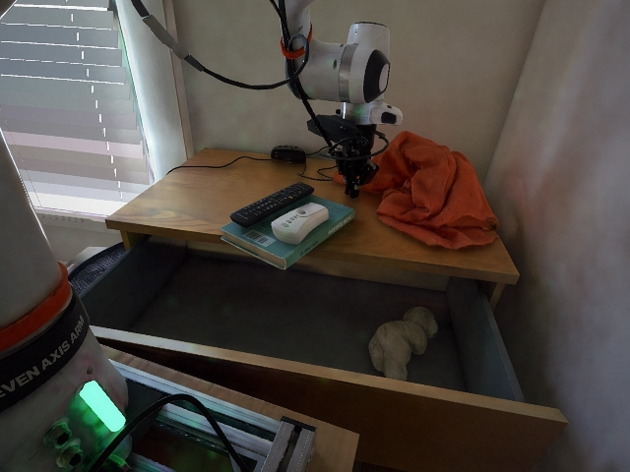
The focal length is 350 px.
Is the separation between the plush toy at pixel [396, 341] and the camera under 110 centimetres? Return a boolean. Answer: True
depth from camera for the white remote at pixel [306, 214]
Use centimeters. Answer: About 64.1 centimetres.
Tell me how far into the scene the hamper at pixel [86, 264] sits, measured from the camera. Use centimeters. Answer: About 116.4 centimetres.
